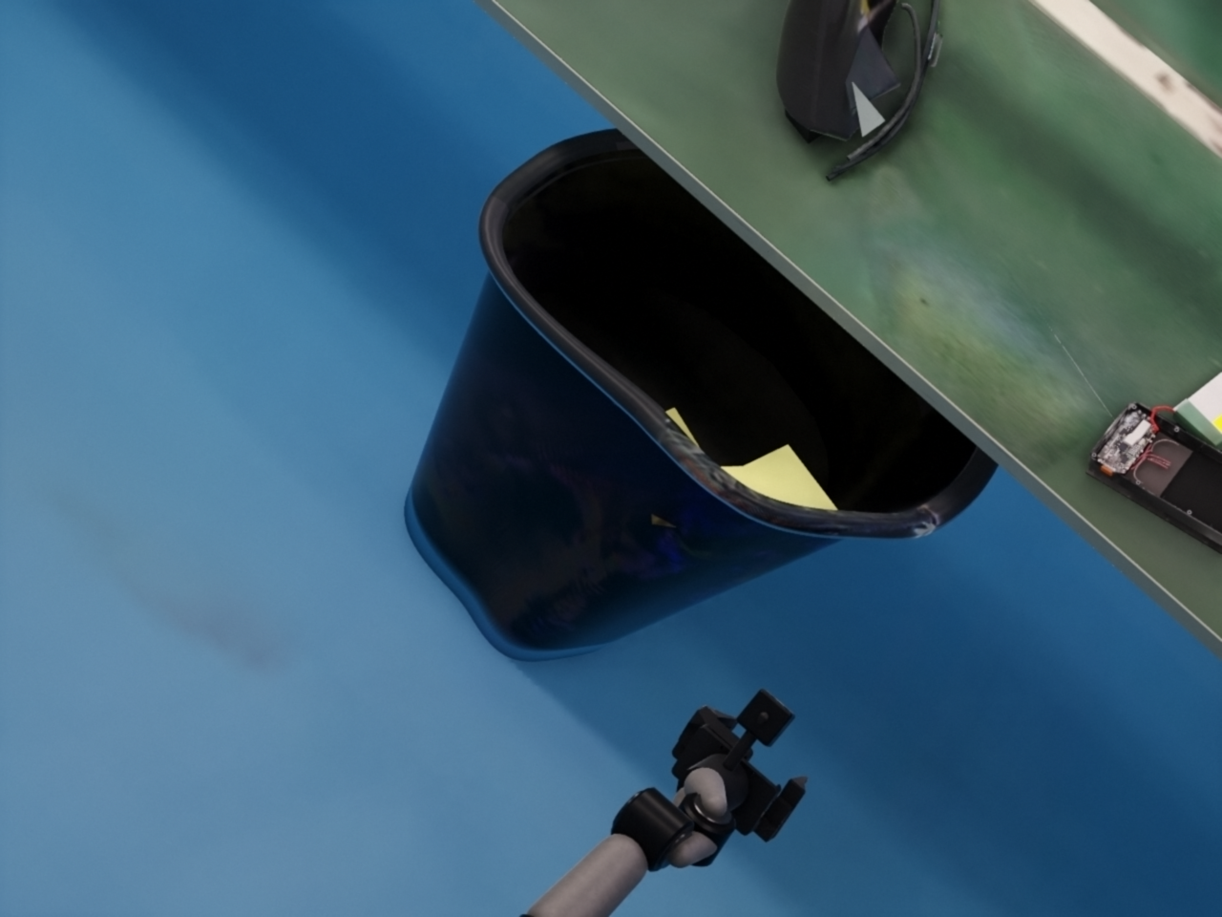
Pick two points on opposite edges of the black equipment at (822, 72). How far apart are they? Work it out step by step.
True span ≈ 12.1 cm
Endpoints: (775, 72), (894, 72)
Span in the image = 894 − 775 = 119 px
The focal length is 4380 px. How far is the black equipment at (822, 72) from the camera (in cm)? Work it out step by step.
Depth = focal length × true span ÷ span in the image = 4380 × 12.1 ÷ 119 = 445.4 cm
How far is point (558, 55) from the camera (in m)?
4.483
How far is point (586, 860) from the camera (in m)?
4.171
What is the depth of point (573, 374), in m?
4.554
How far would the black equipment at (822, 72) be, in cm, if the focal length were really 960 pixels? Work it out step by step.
Depth = focal length × true span ÷ span in the image = 960 × 12.1 ÷ 119 = 97.6 cm
